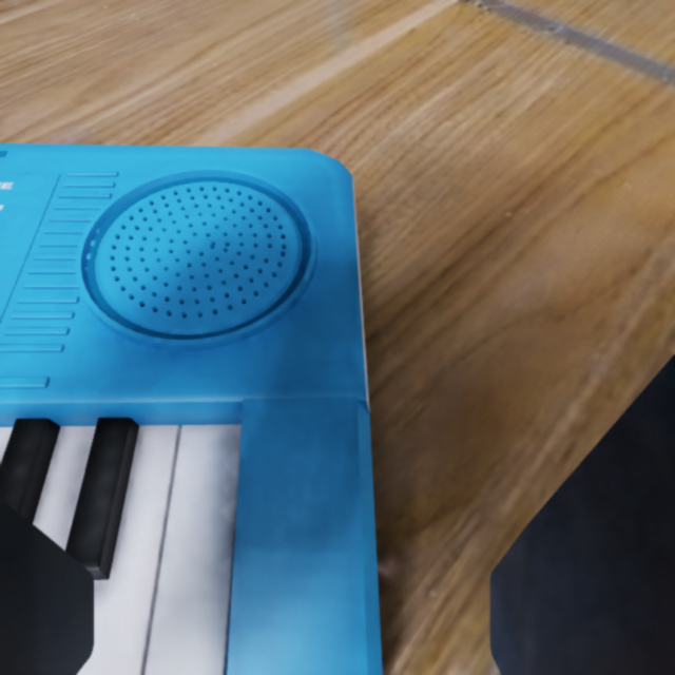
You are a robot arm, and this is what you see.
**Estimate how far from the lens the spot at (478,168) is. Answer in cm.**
I'd estimate 23.4cm.

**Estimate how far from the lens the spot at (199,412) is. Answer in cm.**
I'd estimate 12.0cm.

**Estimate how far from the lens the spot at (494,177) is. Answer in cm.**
I'd estimate 23.0cm.

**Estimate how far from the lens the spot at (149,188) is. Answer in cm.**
I'd estimate 15.3cm.

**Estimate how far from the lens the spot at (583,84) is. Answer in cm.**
I'd estimate 27.6cm.

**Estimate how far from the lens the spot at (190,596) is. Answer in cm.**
I'd estimate 10.5cm.

